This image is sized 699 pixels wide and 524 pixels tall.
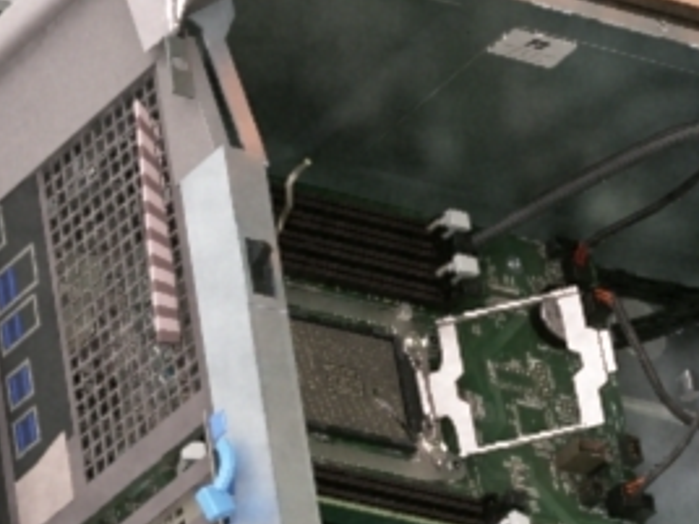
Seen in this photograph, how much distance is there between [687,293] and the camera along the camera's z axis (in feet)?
9.058

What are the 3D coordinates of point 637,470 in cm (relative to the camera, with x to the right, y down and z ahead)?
(11.4, 8.2, 269.7)

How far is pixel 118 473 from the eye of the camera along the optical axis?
242.1cm

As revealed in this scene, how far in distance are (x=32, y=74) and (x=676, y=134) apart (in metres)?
0.277

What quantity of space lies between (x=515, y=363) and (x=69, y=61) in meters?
0.268

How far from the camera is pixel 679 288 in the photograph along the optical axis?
2762mm

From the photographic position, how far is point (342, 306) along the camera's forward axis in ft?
8.616

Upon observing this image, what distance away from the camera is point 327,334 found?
2612mm

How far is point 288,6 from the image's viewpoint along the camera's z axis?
8.364ft

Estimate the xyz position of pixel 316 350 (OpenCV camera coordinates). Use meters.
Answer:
(-0.012, 0.034, 2.604)

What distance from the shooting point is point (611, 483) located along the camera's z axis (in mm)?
2672

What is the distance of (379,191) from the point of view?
2669 mm

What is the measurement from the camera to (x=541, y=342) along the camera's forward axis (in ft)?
8.819

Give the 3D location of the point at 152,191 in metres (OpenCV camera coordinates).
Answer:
(-0.070, -0.025, 2.434)
